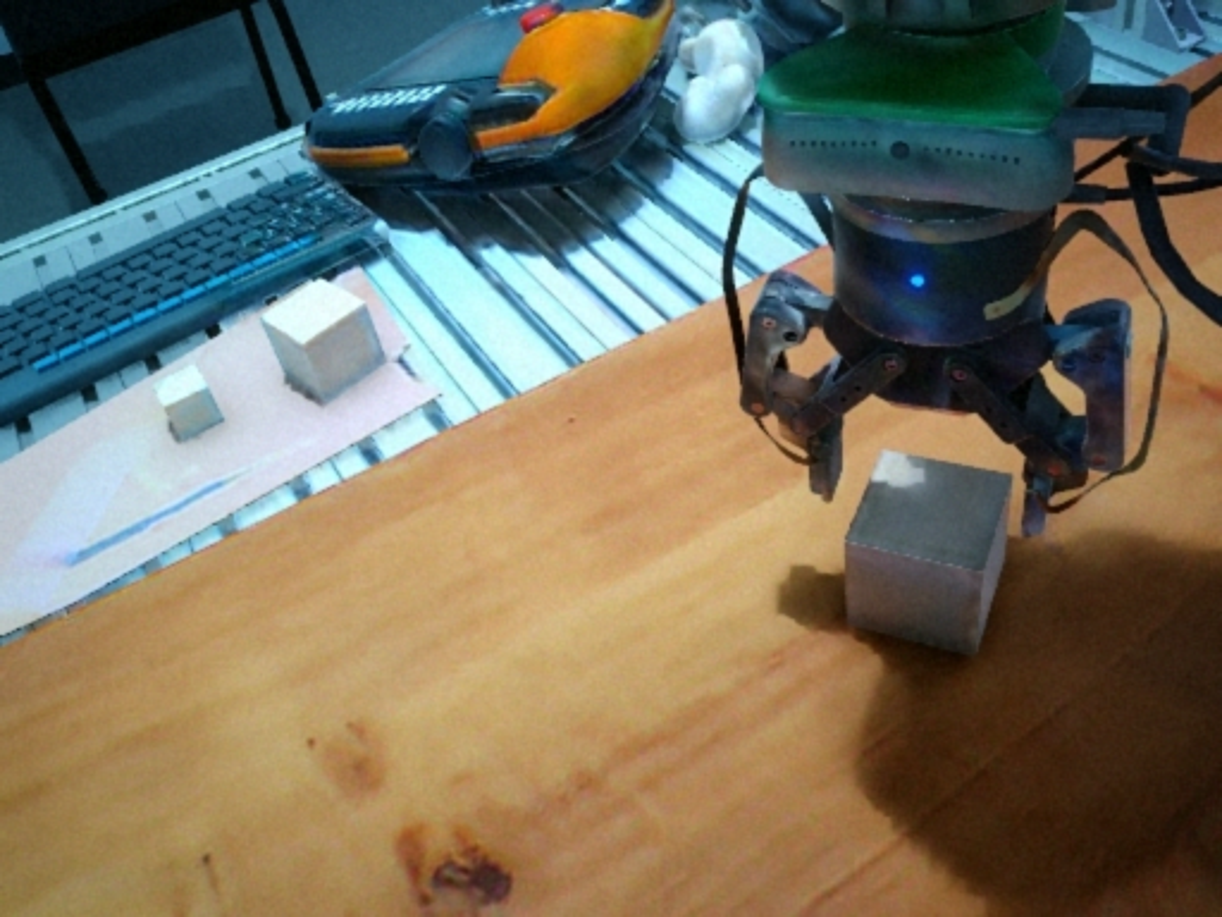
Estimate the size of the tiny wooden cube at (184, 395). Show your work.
Actual span ≈ 3.9 cm
Edges: (174, 374), (202, 432)
Span in the image = sqrt((202 - 174)^2 + (432 - 374)^2) = 64 px
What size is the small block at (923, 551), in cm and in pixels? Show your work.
Actual span ≈ 8.2 cm
Edges: (902, 637), (946, 461)
Span in the image = sqrt((946 - 902)^2 + (637 - 461)^2) = 181 px
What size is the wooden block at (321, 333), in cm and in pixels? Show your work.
Actual span ≈ 6.6 cm
Edges: (296, 294), (354, 384)
Span in the image = sqrt((354 - 296)^2 + (384 - 294)^2) = 107 px
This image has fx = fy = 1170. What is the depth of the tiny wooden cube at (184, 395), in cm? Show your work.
Depth = focal length * actual span / span in the image = 1170 * 3.9 / 64 = 71.3 cm
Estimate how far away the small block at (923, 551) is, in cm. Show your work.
Depth = focal length * actual span / span in the image = 1170 * 8.2 / 181 = 53.0 cm
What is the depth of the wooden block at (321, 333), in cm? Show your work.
Depth = focal length * actual span / span in the image = 1170 * 6.6 / 107 = 72.2 cm
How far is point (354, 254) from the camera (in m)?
0.846
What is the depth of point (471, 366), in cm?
73.6
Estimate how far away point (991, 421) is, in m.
0.440
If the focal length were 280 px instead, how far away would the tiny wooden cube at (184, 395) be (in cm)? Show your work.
Depth = focal length * actual span / span in the image = 280 * 3.9 / 64 = 17.1 cm
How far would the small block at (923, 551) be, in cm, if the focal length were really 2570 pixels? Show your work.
Depth = focal length * actual span / span in the image = 2570 * 8.2 / 181 = 116.4 cm
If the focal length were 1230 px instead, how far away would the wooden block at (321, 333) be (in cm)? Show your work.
Depth = focal length * actual span / span in the image = 1230 * 6.6 / 107 = 75.9 cm
